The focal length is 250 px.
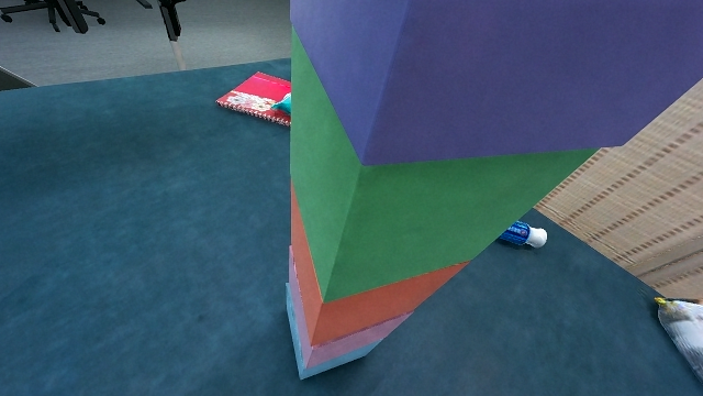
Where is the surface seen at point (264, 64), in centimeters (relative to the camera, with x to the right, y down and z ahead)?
(-24.2, -36.9, 67.8)

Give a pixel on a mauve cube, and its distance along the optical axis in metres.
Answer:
(317, 349), 0.140 metres

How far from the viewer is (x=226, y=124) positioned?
0.472m

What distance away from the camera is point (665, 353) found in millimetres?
326

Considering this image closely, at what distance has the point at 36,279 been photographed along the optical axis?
24.9 cm

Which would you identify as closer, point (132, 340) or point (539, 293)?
point (132, 340)

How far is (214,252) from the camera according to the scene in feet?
0.992

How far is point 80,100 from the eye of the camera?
0.440 meters

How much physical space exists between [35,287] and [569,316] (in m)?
0.626

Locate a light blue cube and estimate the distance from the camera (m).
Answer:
(293, 317), 0.210 m

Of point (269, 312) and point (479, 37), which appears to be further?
point (269, 312)

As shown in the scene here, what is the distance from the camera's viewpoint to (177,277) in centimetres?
27.5

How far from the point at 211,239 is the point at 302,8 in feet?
1.042

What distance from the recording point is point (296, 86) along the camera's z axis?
8.7cm

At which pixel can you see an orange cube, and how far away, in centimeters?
(357,318), 12.5 centimeters

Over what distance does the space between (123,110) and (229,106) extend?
17.5 cm

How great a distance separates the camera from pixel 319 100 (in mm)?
61

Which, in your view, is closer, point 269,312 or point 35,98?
point 269,312

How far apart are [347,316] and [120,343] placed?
0.837 ft

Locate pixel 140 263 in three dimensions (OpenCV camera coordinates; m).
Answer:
(-0.240, 0.074, 0.278)
